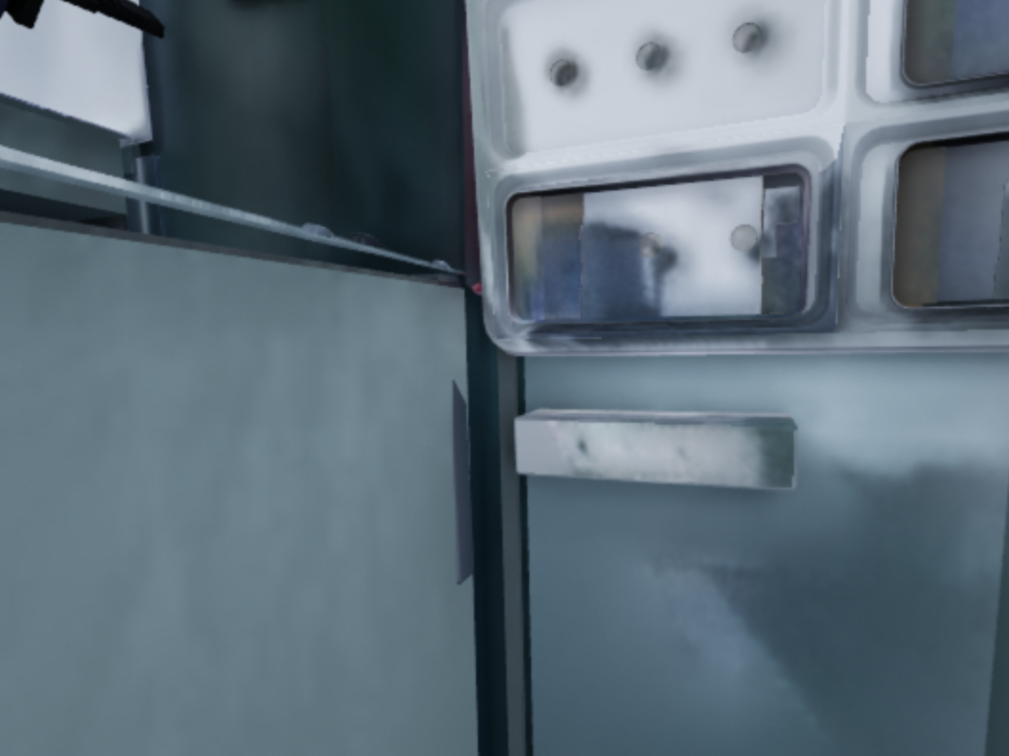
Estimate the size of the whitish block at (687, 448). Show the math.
Physical span ≈ 15.7 cm
Edge pixels: (516, 443), (797, 452)
Span in the image = sqrt((797 - 516)^2 + (452 - 443)^2) = 281 px
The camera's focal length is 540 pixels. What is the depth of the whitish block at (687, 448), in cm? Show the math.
Distance from the camera = focal length * physical span / span in the image = 540 * 15.7 / 281 = 30.2 cm
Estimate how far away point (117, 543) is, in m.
0.17
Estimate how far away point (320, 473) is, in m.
0.25
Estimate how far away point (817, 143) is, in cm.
26.4
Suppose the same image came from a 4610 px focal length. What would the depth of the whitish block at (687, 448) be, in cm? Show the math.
Distance from the camera = focal length * physical span / span in the image = 4610 * 15.7 / 281 = 257.6 cm
